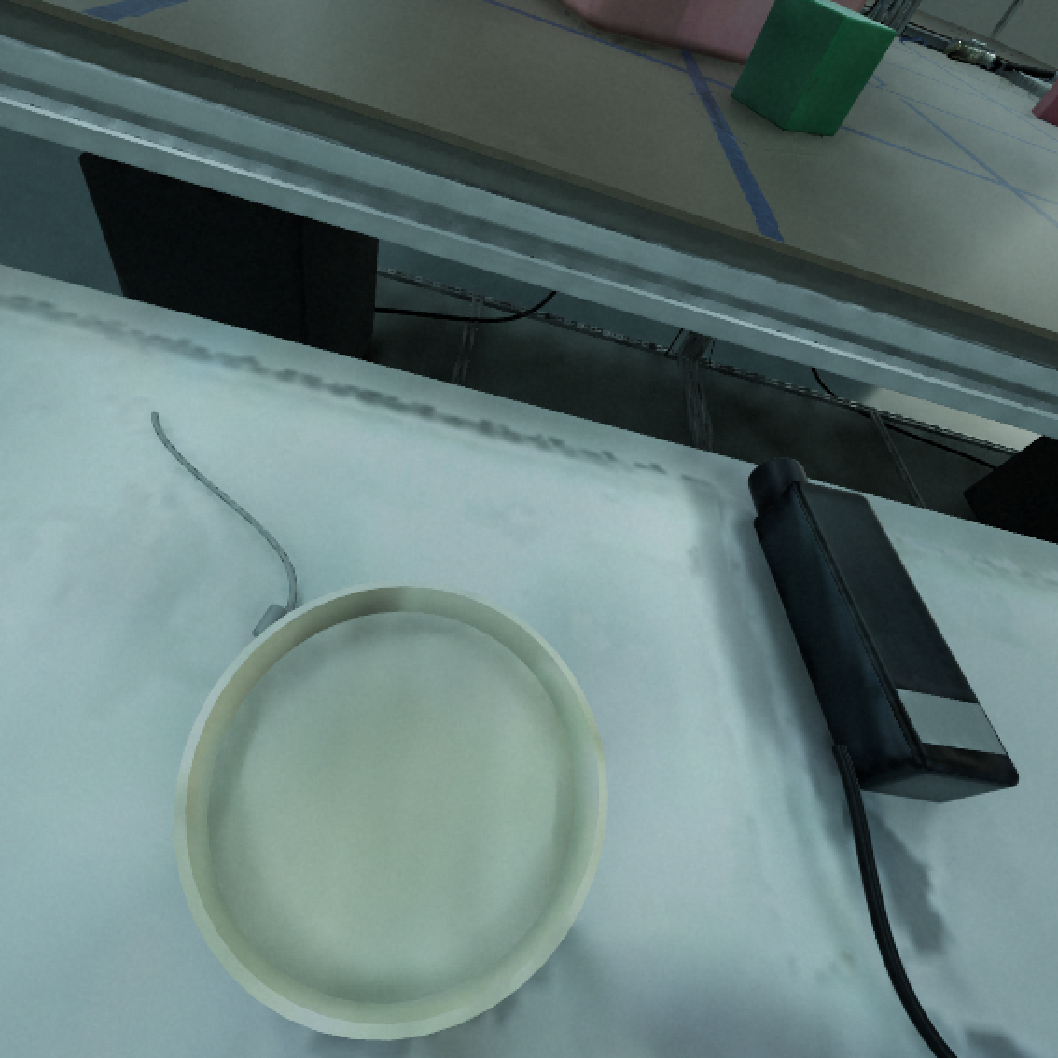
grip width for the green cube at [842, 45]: 6.7 centimeters.
